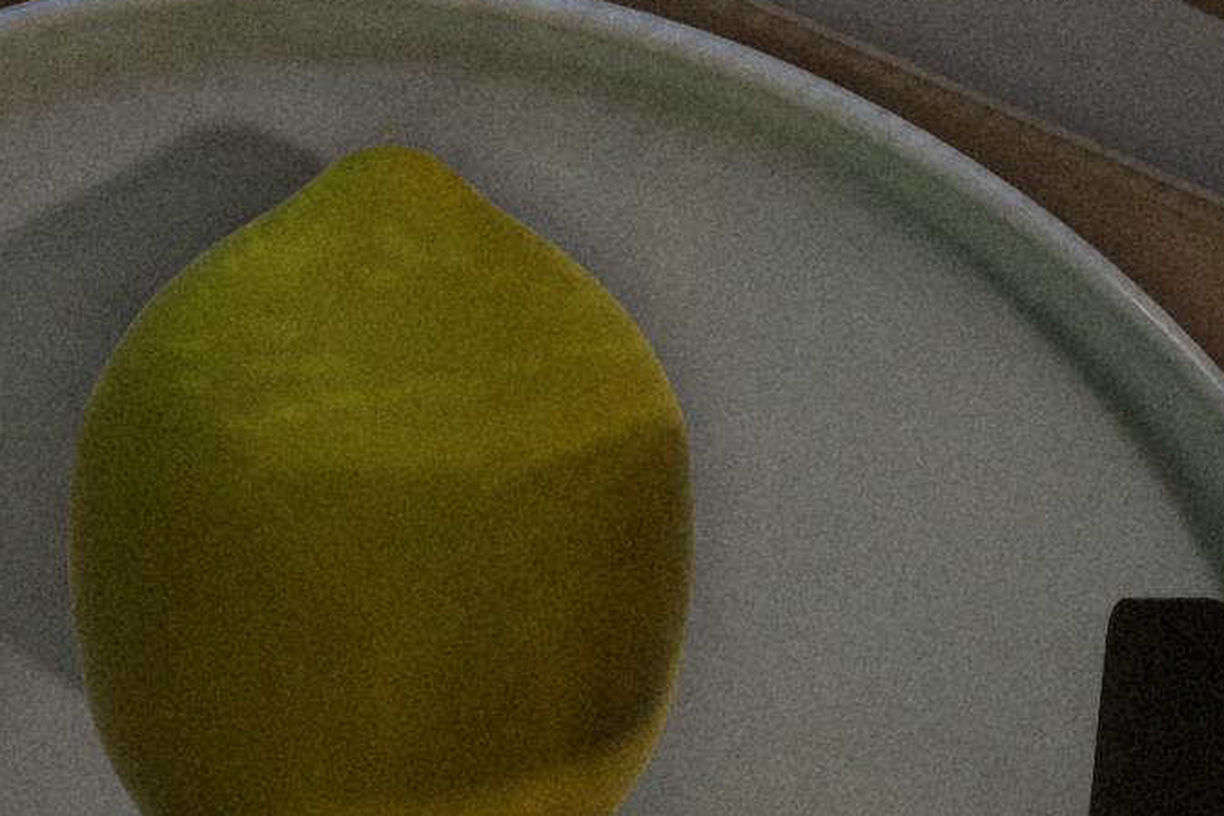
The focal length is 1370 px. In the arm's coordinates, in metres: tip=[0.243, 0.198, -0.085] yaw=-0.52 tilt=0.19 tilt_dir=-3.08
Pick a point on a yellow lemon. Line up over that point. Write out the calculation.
Yellow lemon: at (337, 463)
Where the gripper would land: (464, 604)
Error right in the picture: about -0.011 m
Error up in the picture: about 0.011 m
Picture right, in the arm's axes = (cos(yaw), sin(yaw)) = (cos(-0.52), sin(-0.52)) = (0.868, -0.497)
Picture up, in the arm's axes = (-sin(yaw), cos(yaw)) = (0.497, 0.868)
Move = error right * picture right + error up * picture up = -0.011 * (0.868, -0.497) + 0.011 * (0.497, 0.868) = (-0.004, 0.015) m
Goal = tip + move = (0.243, 0.198) + (-0.004, 0.015) = (0.239, 0.213) m
Distance to move = sqrt((-0.004)^2 + 0.015^2) = 0.016 m
Lined up to begin with (within 0.02 m)? 0.016 < 0.02, so yes
